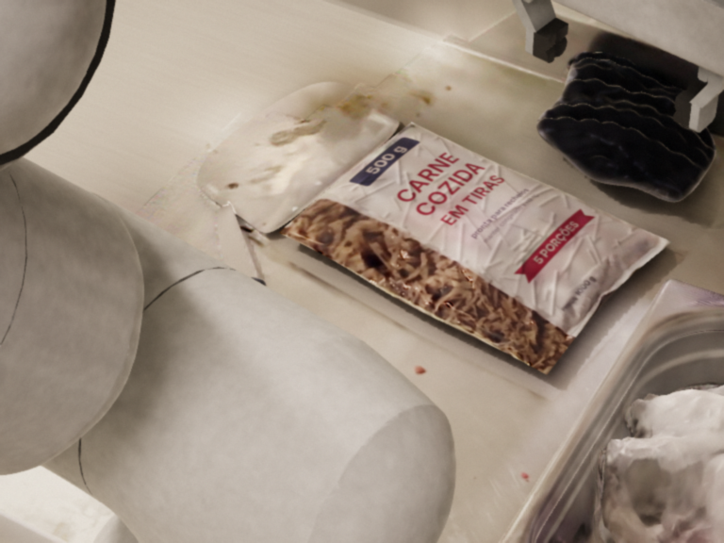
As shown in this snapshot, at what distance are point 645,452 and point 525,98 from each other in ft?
1.620

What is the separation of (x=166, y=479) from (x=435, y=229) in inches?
30.87

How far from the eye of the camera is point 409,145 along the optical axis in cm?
161.2

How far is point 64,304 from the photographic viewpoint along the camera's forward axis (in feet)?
2.148

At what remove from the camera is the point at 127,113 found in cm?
169.0

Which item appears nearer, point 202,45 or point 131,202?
point 131,202

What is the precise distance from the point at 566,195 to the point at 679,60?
0.160 meters

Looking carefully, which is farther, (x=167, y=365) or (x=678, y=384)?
(x=678, y=384)

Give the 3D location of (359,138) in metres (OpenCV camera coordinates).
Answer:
(-0.002, -0.108, 1.634)

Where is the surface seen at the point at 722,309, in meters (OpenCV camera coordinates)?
(0.245, 0.026, 1.368)

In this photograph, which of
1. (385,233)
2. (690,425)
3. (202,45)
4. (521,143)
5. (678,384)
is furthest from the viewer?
(202,45)

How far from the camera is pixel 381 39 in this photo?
5.774 ft

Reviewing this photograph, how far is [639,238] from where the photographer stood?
1.537m

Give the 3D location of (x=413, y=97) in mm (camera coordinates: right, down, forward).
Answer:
(43, -147, 1698)

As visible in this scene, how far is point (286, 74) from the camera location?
67.90 inches

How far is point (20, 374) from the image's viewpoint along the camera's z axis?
0.646 metres

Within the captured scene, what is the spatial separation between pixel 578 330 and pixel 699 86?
47.9cm

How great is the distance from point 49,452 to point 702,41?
41.7 cm

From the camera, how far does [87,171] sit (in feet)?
5.365

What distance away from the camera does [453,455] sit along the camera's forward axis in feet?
2.570

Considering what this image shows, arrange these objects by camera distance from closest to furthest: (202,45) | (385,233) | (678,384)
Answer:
(678,384) → (385,233) → (202,45)

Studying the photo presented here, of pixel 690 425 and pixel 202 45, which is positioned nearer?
pixel 690 425

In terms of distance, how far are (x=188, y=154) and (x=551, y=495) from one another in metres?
0.531
